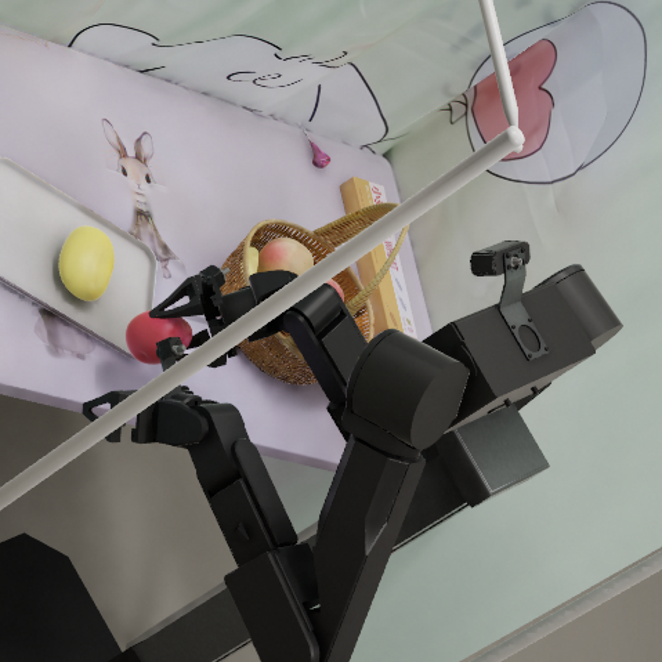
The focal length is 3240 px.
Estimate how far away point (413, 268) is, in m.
5.18
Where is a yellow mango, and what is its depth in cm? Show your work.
Location: (79, 248)
Opposite edges: (60, 254), (111, 271)
Apparent size = sqrt((111 - 60)^2 + (271 - 254)^2) = 54 px
Actual size ≈ 7.6 cm
Depth = focal length * actual size / apparent size = 3240 * 7.6 / 54 = 456.0 cm
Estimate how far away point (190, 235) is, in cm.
481.1
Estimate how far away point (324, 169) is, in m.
5.13
